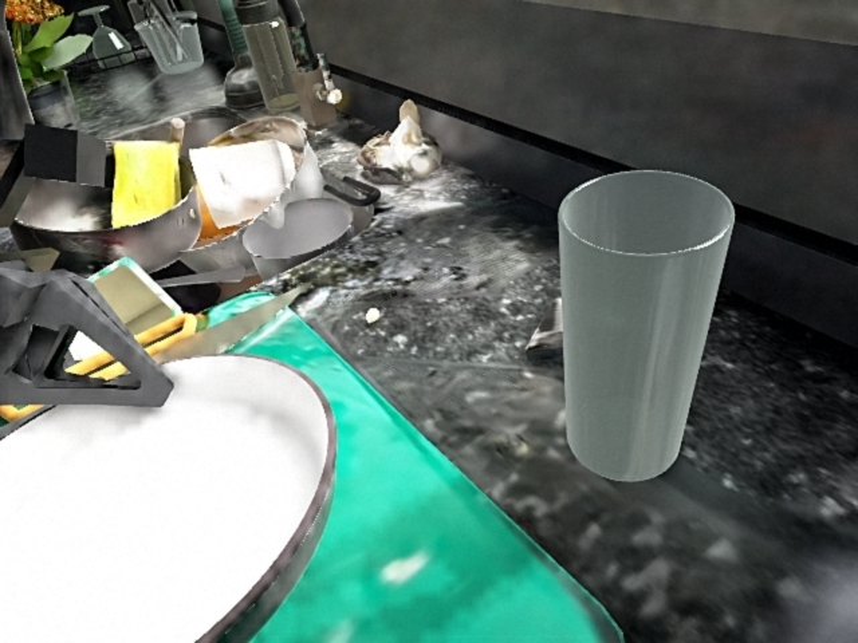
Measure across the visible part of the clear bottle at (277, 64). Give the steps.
True span ≈ 5.5 cm
Edge pixels: (254, 71), (293, 60)
Span in the image = √((293 - 254)² + (71 - 60)²) = 41 px
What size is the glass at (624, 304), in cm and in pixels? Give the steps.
True span ≈ 15.3 cm
Edge pixels: (586, 467), (657, 171)
Span in the image = √((657 - 586)² + (467 - 171)²) = 304 px
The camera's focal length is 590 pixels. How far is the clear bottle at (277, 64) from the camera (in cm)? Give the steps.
Depth = focal length · true span / span in the image = 590 · 5.5 / 41 = 79.1 cm
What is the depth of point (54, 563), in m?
0.259
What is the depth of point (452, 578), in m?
0.278
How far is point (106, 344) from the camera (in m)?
0.301
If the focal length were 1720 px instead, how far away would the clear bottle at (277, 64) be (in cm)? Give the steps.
Depth = focal length · true span / span in the image = 1720 · 5.5 / 41 = 230.7 cm
